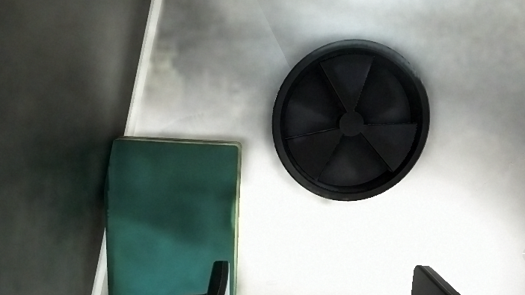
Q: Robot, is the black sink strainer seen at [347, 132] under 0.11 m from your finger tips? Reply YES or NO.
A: YES.
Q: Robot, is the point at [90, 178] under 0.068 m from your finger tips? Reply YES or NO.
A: NO.
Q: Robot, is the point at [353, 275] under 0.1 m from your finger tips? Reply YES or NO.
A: YES.
